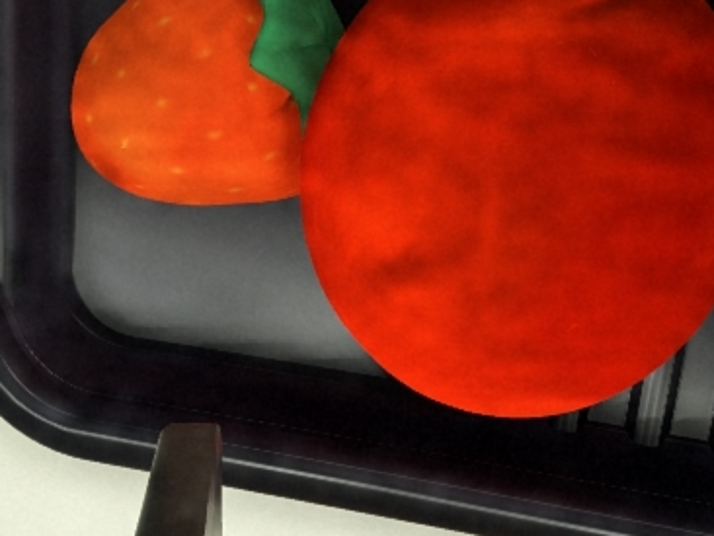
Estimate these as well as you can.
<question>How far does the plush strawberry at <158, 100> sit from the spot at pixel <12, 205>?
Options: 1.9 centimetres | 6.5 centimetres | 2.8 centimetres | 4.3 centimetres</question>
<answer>6.5 centimetres</answer>
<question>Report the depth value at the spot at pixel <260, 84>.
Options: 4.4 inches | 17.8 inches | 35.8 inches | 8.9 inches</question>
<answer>8.9 inches</answer>
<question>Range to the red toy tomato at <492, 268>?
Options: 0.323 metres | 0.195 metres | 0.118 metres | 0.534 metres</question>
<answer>0.195 metres</answer>
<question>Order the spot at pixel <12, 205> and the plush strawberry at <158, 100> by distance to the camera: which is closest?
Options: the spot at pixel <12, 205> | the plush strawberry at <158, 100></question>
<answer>the plush strawberry at <158, 100></answer>
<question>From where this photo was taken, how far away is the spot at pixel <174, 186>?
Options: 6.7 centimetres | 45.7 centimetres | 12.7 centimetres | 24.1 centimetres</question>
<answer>24.1 centimetres</answer>
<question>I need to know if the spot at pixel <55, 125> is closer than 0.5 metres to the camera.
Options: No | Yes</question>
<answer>Yes</answer>
